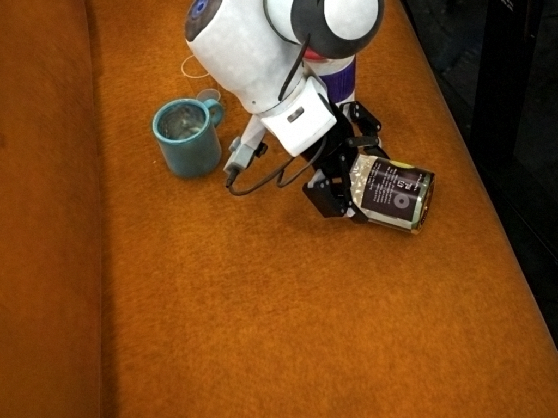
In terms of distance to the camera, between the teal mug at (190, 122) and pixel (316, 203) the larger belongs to the teal mug at (190, 122).
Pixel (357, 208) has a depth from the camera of 104.6 cm.
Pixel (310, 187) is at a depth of 100.2 cm.
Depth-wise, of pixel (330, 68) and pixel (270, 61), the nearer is pixel (270, 61).
